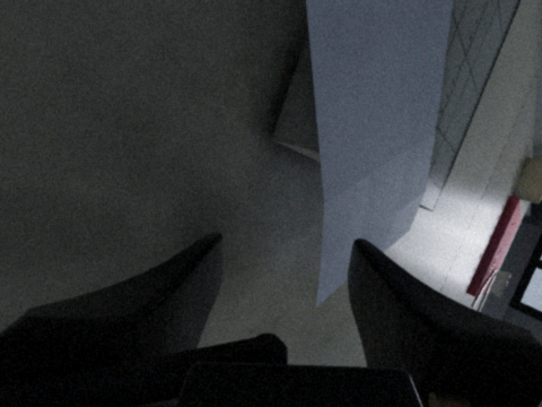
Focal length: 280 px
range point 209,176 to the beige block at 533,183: 1038mm
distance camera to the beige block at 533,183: 764mm
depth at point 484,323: 53mm
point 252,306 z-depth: 174mm
